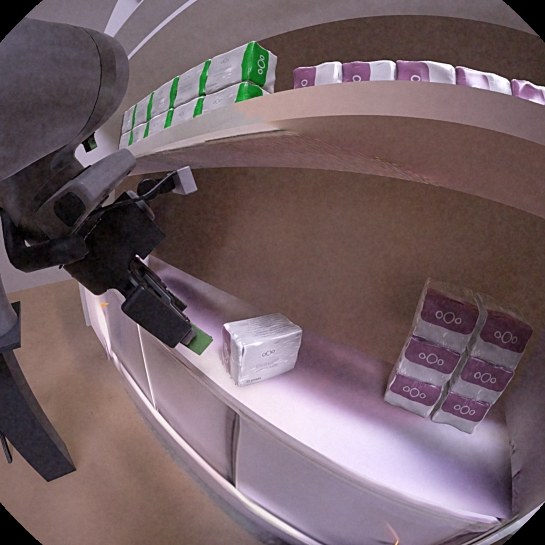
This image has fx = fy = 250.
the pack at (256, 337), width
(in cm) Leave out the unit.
11.4
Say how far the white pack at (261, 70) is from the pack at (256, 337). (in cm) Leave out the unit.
37.2
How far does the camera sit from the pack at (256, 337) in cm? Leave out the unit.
30.5
